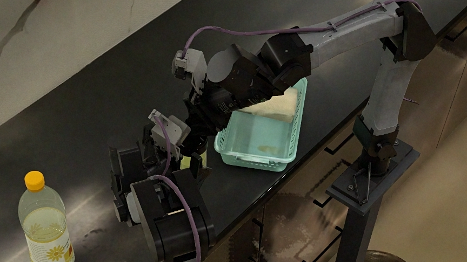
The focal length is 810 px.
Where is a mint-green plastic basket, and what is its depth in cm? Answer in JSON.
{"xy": [259, 138], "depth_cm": 182.4}
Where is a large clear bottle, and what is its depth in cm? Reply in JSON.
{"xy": [39, 220], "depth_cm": 144.0}
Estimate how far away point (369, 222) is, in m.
1.863
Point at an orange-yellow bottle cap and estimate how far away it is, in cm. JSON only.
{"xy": [33, 184], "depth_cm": 139.7}
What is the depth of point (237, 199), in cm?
171.9
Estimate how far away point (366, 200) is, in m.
1.681
